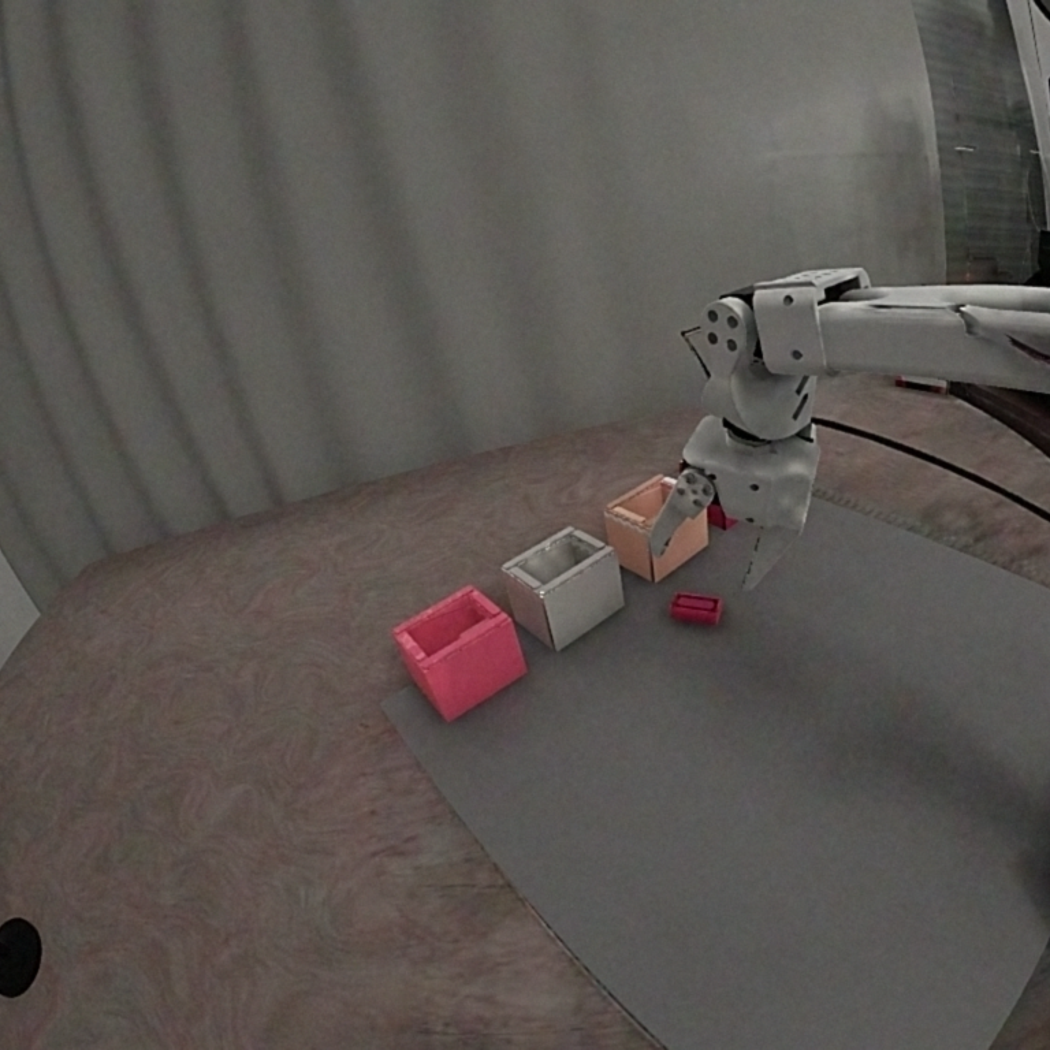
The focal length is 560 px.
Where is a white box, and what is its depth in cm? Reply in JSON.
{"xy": [540, 591], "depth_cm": 34.0}
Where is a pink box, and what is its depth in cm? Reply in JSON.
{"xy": [468, 661], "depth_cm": 32.1}
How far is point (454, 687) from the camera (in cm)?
32.2
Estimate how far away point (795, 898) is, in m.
0.186
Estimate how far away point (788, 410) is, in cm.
23.5
